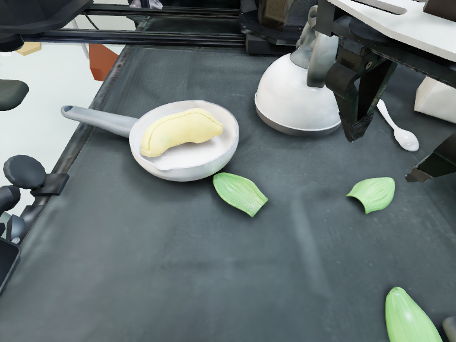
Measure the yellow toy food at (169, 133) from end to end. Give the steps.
Real size ≈ 8.3 cm
Edge pixels: (141, 142), (216, 119)
Apparent size = √((216 − 141)² + (142 − 119)²) = 78 px
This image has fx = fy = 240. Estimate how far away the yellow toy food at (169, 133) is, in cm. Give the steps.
Distance from the camera = focal length × real size ÷ apparent size = 240 × 8.3 ÷ 78 = 25.5 cm
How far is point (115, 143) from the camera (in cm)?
27.9
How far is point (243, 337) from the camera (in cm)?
16.0
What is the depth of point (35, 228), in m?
0.205
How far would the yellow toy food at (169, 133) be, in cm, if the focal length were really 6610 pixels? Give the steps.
Distance from the camera = focal length × real size ÷ apparent size = 6610 × 8.3 ÷ 78 = 703.4 cm
